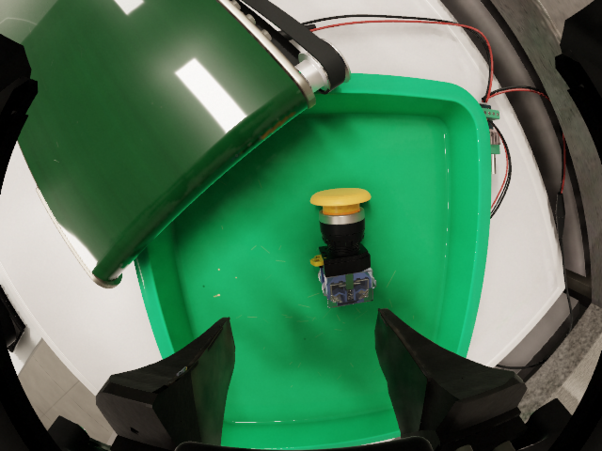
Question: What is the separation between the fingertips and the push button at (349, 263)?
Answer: Distance is 5.9 cm.

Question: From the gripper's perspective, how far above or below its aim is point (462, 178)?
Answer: It's 6.6 cm up.

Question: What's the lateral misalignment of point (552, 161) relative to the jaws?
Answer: Something like 25.1 cm right.

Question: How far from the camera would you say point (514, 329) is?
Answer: 22.8 cm.

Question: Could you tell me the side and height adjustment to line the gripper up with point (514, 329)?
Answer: 24.7 cm right and 9.9 cm down, then it's aligned.

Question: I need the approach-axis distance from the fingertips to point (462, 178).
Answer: About 7.3 cm, forward only.

